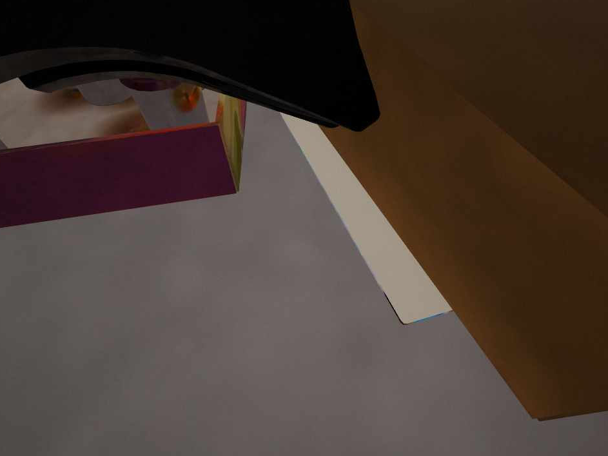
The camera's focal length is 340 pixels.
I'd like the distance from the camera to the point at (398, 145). Approximately 0.131 meters.
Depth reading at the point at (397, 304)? Approximately 0.147 meters.
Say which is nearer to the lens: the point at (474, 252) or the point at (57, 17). The point at (57, 17).
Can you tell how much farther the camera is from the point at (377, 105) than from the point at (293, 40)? Approximately 0.024 meters.
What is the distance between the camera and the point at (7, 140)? Approximately 0.240 meters.
